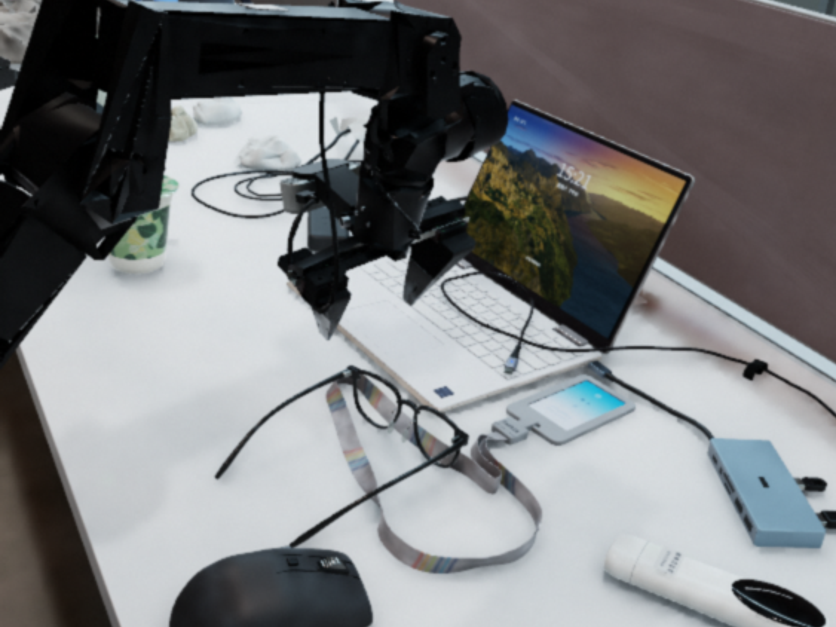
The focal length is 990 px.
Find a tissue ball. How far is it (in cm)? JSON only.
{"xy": [282, 156], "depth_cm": 144.9}
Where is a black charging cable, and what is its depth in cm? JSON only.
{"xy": [759, 366], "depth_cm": 102.0}
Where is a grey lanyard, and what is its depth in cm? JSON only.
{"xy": [541, 416], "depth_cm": 90.3}
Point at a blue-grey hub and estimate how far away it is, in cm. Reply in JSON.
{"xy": [747, 467], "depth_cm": 84.1}
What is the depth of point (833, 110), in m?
0.975
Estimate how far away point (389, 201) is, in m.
0.739
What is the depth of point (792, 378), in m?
1.029
